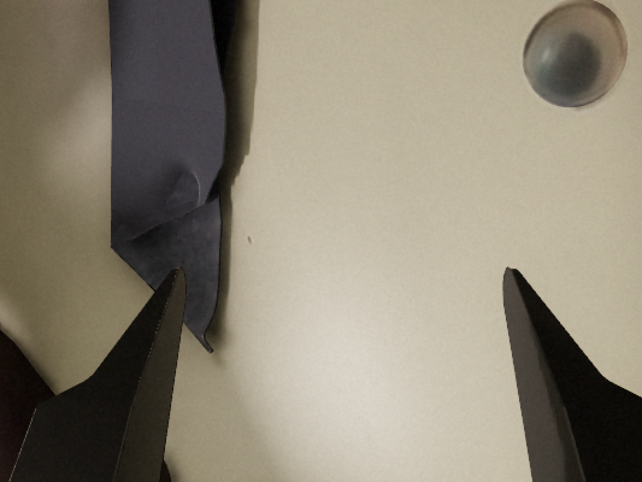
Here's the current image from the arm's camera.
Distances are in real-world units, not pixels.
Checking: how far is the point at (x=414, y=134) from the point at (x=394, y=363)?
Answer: 72 millimetres
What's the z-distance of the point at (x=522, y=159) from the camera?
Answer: 206 millimetres
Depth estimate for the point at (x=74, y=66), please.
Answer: 317 millimetres
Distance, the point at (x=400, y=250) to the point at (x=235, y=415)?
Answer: 101 millimetres
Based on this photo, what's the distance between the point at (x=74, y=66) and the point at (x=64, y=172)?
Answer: 46 millimetres
